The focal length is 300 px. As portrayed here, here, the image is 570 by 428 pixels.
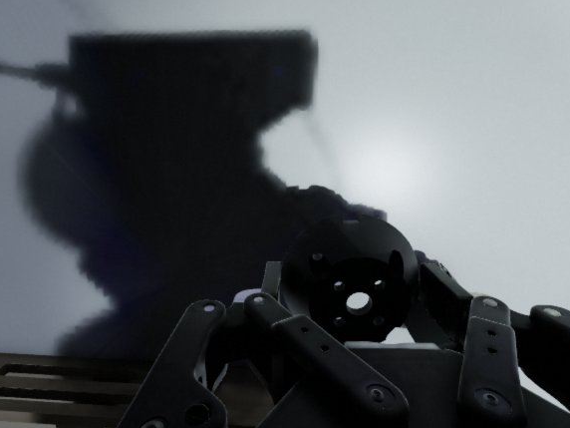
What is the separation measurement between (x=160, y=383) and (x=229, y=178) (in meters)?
0.150

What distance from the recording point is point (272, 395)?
10.3cm

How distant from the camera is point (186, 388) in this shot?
0.074 meters

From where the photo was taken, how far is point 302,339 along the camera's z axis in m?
0.086

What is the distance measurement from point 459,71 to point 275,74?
0.119 m

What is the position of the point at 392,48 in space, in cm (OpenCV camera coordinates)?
(6.8, -10.5, 18.6)

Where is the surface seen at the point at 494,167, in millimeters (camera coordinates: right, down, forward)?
(143, -32, 203)

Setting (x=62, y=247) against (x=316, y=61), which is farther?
(x=62, y=247)

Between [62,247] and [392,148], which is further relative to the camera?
[62,247]

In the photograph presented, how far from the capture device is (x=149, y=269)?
0.228 metres

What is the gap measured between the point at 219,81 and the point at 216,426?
187 millimetres

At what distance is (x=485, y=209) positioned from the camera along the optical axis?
8.30 inches

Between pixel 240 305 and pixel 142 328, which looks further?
pixel 142 328

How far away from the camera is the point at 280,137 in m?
0.201

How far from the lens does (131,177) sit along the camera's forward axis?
0.210 m

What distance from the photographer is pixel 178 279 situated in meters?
0.229

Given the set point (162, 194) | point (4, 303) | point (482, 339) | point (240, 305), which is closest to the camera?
point (482, 339)

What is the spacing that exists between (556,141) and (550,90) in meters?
0.034

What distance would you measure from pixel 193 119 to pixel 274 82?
6.0 centimetres

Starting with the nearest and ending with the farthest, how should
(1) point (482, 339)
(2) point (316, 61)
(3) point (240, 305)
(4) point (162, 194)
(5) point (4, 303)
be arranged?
(1) point (482, 339) < (3) point (240, 305) < (2) point (316, 61) < (4) point (162, 194) < (5) point (4, 303)

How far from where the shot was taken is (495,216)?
0.696ft

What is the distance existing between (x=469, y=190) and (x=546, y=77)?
0.271 ft

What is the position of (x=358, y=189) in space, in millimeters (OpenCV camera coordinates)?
(52, -18, 209)
